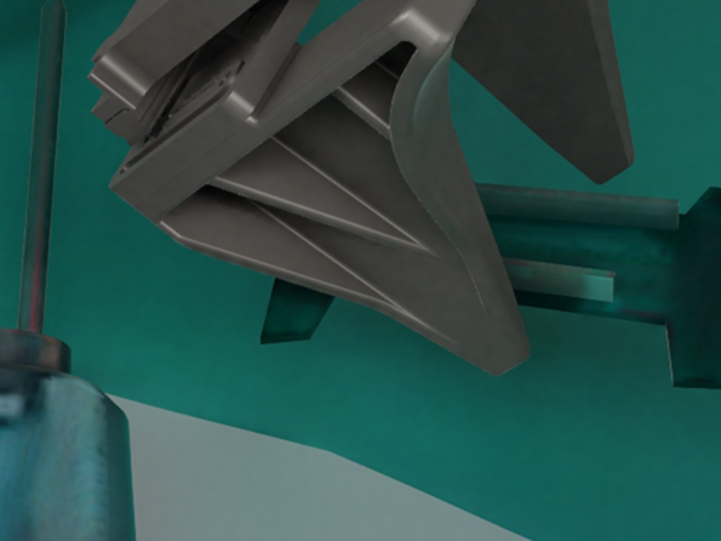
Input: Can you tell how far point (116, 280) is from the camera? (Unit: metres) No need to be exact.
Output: 0.99 m
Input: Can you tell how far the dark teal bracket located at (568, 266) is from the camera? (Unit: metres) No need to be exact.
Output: 0.84 m
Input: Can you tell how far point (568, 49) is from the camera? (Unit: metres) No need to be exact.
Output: 0.84 m
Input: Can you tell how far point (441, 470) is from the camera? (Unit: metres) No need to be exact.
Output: 0.97 m
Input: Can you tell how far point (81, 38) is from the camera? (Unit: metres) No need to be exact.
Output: 1.02 m
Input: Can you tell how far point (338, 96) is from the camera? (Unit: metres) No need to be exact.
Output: 0.76 m
